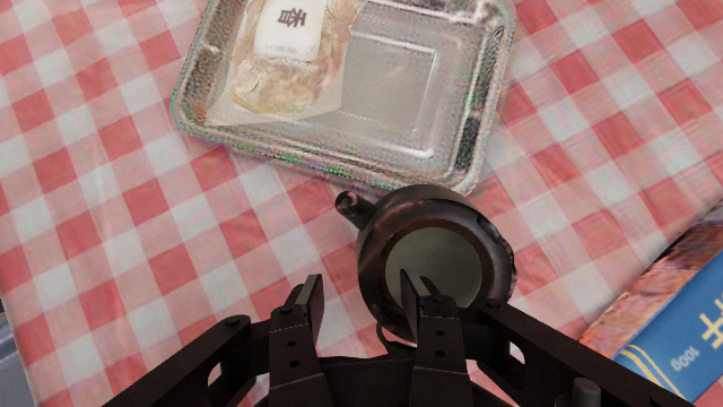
**what is distance of the point at (397, 115) to the camera
Roughly is fine. Say it as you would aloud.**
twenty-three centimetres

**the depth at the point at (63, 74)? Roughly is fine. Say it as you would aloud.**
twenty-five centimetres

**How far away does the point at (104, 29) sit from the point where this was shot? Roughly is fine. Say it as you would aloud.**
twenty-five centimetres

